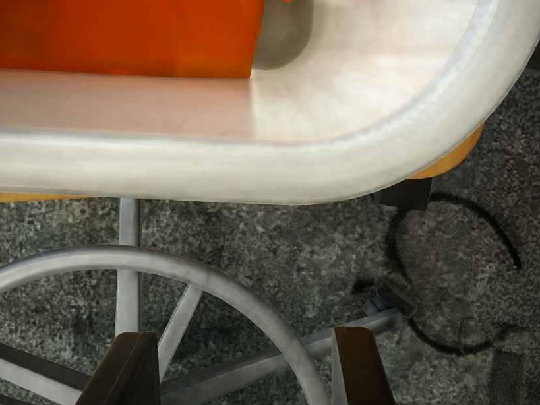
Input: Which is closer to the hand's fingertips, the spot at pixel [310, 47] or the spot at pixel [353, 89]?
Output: spot at pixel [353, 89]
